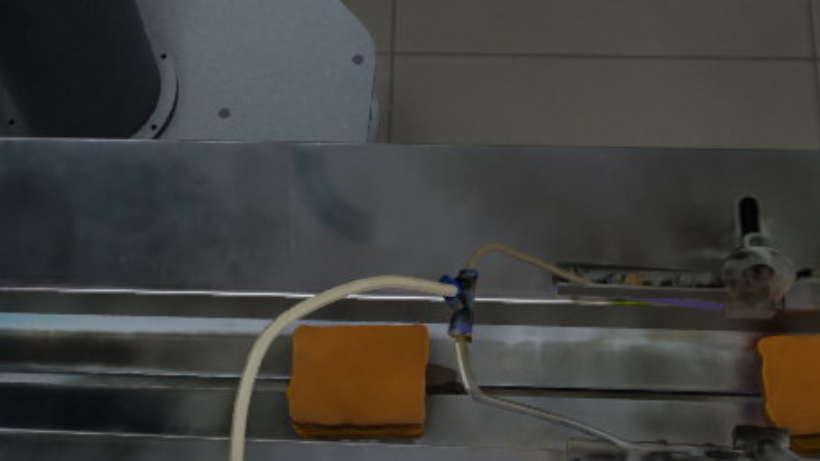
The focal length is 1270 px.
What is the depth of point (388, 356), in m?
0.832
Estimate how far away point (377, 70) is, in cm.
184.5
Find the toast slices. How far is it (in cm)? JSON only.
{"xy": [411, 433], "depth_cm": 82.7}
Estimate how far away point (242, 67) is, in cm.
140.6
